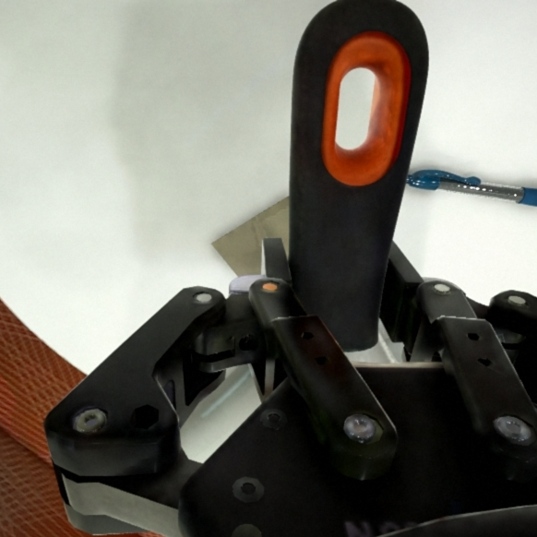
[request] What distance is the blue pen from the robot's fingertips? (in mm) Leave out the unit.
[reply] 190
